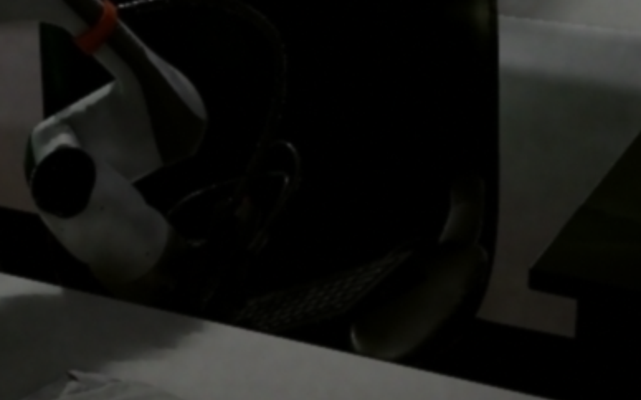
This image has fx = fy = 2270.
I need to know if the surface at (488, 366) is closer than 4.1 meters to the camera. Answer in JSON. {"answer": true}
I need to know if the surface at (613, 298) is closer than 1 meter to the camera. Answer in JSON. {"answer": false}
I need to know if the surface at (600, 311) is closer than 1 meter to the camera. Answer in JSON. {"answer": false}
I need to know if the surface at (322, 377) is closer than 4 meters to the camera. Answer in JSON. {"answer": true}
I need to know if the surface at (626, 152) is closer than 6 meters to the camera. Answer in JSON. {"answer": true}
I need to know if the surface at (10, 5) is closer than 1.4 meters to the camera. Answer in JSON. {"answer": false}
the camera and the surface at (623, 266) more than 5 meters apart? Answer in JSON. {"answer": false}
